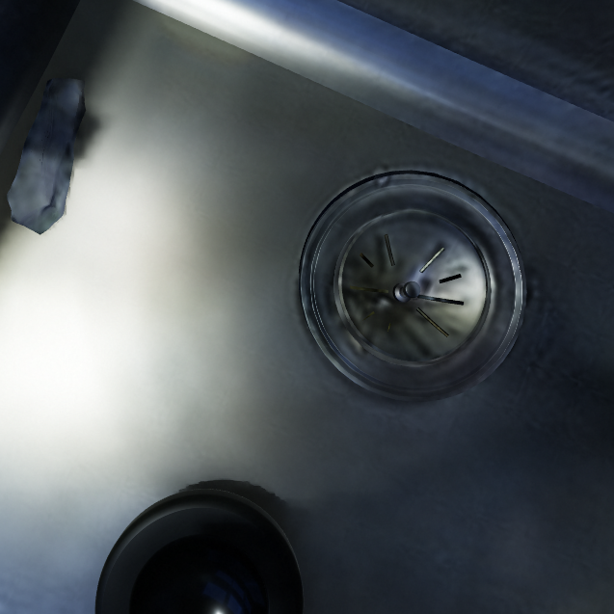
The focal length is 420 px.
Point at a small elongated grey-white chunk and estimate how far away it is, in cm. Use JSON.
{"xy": [37, 196], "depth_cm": 21.4}
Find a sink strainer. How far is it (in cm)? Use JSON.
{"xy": [441, 302], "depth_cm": 23.6}
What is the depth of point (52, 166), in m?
0.22
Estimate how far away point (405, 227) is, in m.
0.23
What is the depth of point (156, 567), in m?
0.19
